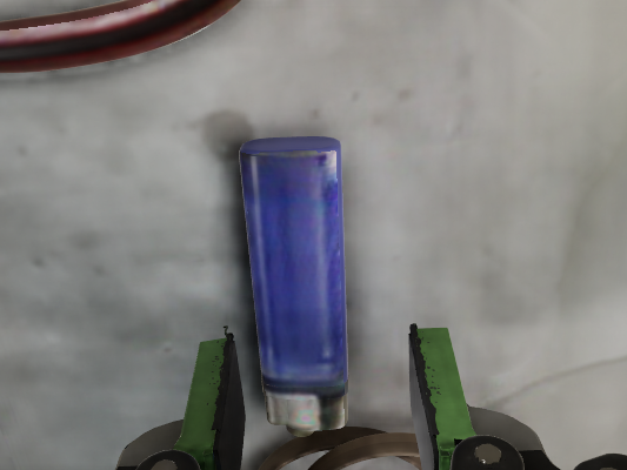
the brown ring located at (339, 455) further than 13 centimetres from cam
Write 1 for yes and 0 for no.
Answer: 1
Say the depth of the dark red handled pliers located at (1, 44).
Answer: roughly 13.9 centimetres
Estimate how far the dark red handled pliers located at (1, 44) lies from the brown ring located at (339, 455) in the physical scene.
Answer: roughly 13.4 centimetres
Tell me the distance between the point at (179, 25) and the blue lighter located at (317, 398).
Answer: roughly 10.1 centimetres
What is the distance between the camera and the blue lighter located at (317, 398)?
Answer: roughly 17.9 centimetres
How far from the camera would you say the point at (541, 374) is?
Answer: roughly 19.1 centimetres
